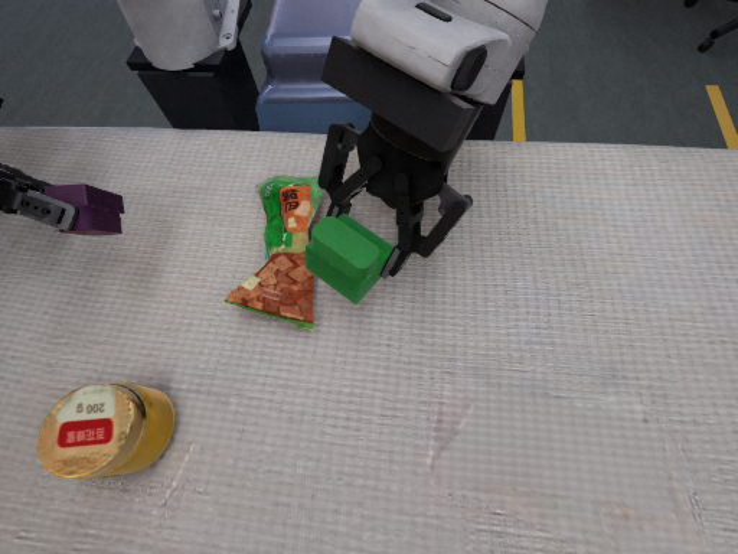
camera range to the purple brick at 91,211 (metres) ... 0.315
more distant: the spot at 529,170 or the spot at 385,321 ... spot at 529,170
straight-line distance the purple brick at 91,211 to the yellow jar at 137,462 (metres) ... 0.229
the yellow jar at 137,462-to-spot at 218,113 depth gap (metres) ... 0.359
